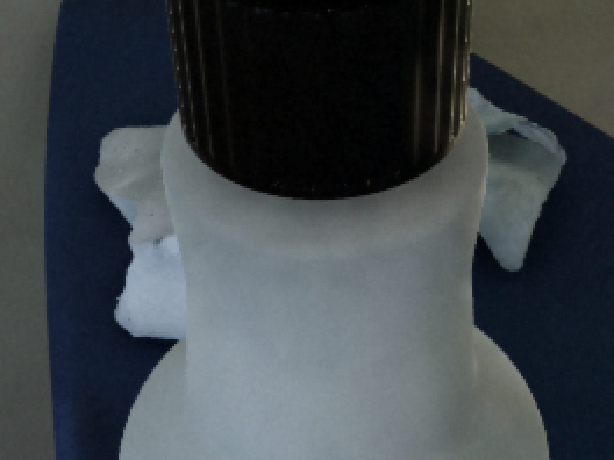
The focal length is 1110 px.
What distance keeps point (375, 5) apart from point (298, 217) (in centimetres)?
2.7

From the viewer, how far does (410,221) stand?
0.121 meters

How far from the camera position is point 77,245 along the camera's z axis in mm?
387

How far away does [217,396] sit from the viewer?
146 millimetres

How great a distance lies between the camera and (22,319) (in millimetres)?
655

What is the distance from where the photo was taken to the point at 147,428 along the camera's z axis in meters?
0.168

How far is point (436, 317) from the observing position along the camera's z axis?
135mm

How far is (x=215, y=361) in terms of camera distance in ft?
0.468

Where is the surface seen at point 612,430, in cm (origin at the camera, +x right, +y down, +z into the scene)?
(8.9, 5.9, 32.0)

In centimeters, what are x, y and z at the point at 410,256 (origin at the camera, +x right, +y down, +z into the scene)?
(1.2, 0.3, 12.3)

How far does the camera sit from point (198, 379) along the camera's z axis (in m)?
0.150

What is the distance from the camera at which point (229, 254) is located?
124mm

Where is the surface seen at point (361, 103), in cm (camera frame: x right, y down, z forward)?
(0.5, -1.3, 11.0)
